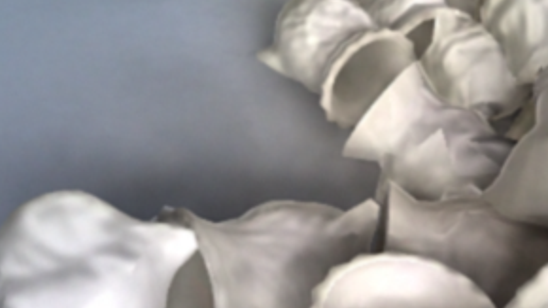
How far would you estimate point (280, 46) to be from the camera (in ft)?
0.541

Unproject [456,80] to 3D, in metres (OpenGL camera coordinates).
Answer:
(0.039, 0.016, -0.149)

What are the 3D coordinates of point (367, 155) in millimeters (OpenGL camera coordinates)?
(19, 0, -144)

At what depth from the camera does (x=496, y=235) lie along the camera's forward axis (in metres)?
0.111

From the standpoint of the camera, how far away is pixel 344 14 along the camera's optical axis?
0.156m

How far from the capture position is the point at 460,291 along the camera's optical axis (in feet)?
0.317

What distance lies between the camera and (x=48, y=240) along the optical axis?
0.303 feet

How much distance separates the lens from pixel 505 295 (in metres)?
0.109

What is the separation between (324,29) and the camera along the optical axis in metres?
0.154

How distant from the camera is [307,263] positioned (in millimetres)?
107

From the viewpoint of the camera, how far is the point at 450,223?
0.113 m
